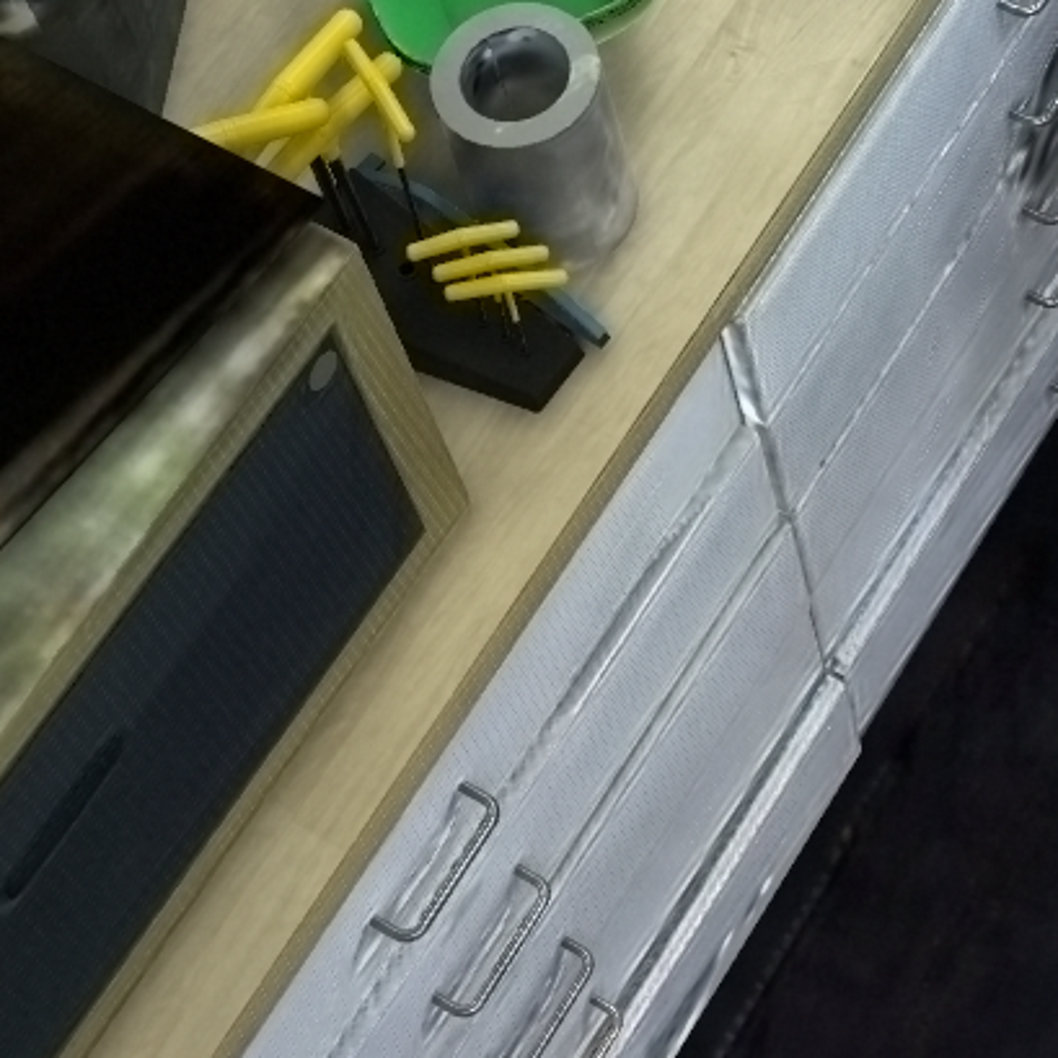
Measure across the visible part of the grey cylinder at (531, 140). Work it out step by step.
Actual span ≈ 10.2 cm
Edge pixels: (458, 165), (615, 113)
Span in the image = √((615 - 458)² + (165 - 113)²) = 165 px
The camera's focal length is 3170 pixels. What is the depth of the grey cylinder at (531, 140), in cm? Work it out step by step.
Depth = focal length · actual span / span in the image = 3170 · 10.2 / 165 = 196.0 cm
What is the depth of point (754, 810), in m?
2.500
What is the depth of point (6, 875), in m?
1.651
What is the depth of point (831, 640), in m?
2.528
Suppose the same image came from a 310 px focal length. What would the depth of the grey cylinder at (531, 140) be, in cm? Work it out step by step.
Depth = focal length · actual span / span in the image = 310 · 10.2 / 165 = 19.2 cm
